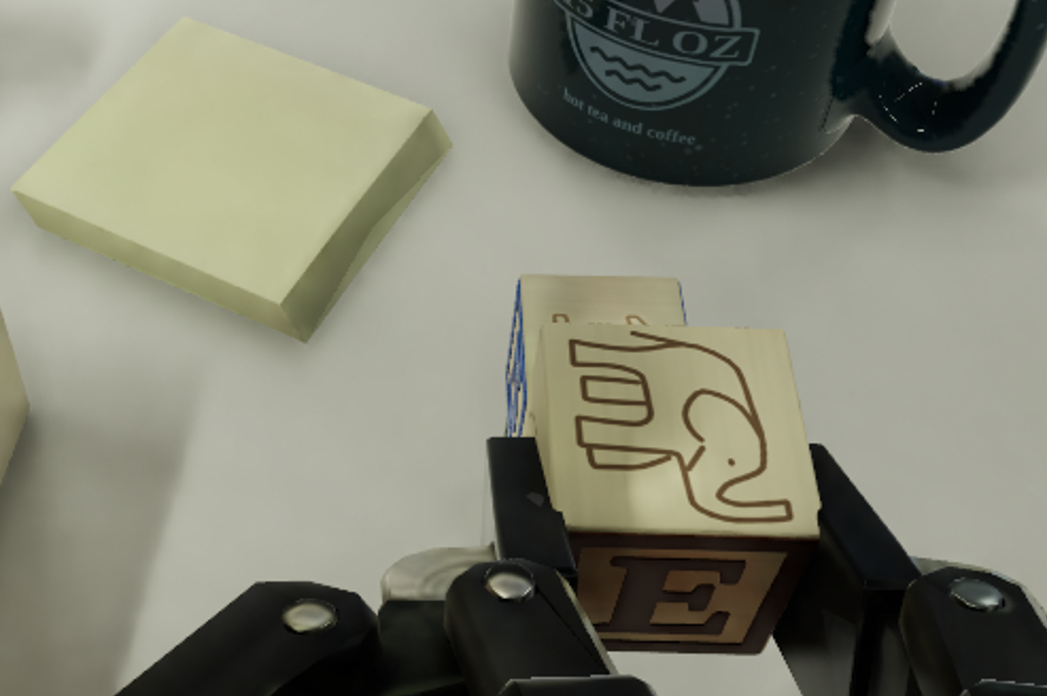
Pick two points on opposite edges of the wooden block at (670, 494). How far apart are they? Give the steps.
Physical span ~ 4.0 cm
Edges: (666, 653), (675, 324)
Apparent span = sqrt((675 - 666)**2 + (653 - 324)**2) = 329 px
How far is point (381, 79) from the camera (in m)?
0.37
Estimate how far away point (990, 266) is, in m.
0.33
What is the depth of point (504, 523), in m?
0.14
